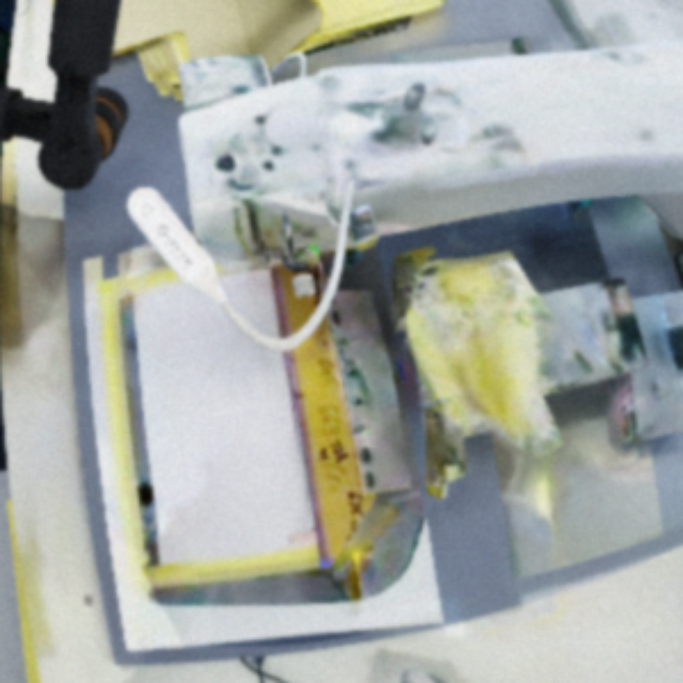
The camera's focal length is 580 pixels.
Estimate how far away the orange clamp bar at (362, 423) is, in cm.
63.9
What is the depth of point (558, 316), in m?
0.541
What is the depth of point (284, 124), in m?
0.431
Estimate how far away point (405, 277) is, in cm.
56.5
